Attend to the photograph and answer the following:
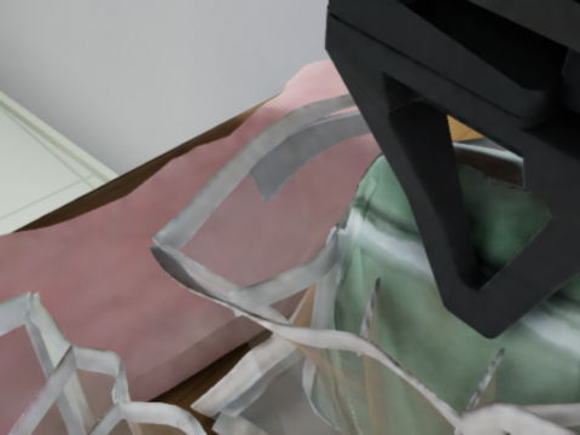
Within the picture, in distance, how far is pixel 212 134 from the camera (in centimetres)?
40.4

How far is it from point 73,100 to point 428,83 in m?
1.87

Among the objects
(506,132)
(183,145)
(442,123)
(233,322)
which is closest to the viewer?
(506,132)

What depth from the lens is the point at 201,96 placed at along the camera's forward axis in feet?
4.90

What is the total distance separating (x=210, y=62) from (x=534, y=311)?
1.28 meters

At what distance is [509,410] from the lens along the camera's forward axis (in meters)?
0.16

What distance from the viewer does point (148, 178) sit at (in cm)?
37.9

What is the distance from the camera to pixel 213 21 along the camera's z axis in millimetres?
1356

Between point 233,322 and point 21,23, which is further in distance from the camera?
point 21,23

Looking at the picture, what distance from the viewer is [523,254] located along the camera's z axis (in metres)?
0.16

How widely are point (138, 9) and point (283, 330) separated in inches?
55.13

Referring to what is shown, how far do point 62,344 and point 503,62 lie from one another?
11.7 cm

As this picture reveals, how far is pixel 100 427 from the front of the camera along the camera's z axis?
0.18 meters

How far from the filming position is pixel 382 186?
0.668 ft

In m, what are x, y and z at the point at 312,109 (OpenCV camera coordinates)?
(0.007, -0.032, 0.249)

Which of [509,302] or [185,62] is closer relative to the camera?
[509,302]

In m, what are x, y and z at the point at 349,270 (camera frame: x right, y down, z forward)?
(0.015, 0.013, 0.216)

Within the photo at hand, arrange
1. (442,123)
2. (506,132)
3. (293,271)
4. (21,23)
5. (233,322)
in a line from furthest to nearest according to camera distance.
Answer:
(21,23), (233,322), (293,271), (442,123), (506,132)

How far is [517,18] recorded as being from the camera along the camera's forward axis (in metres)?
0.11

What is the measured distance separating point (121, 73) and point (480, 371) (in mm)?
1566

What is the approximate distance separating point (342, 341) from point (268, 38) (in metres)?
1.11

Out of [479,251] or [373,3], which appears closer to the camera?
[373,3]

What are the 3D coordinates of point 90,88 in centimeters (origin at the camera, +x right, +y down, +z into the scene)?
(-43.1, -27.7, 182.6)
